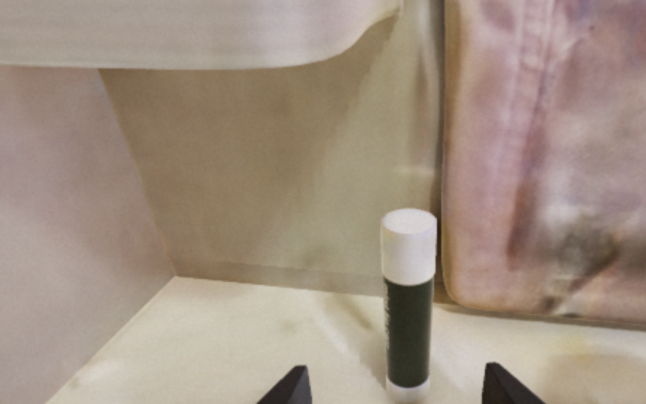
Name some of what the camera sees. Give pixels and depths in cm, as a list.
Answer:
- lip balm stick (408,304): 12.3 cm

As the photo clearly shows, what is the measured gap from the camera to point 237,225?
207mm

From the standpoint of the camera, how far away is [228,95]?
0.181m

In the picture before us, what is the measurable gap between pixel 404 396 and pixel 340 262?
0.236ft

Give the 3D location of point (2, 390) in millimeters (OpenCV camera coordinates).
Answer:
(-100, 64, 151)

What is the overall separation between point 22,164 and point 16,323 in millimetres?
51

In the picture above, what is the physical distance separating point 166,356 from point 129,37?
14.1cm

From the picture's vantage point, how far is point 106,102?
0.647 ft

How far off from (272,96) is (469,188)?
7.9cm

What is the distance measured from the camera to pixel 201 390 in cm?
16.1

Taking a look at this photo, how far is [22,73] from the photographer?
165mm

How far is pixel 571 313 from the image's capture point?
0.158 m

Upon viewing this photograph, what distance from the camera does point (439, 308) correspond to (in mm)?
187

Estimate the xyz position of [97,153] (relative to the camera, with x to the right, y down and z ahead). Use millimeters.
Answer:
(-82, -14, 192)

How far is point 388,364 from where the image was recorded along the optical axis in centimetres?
14.0
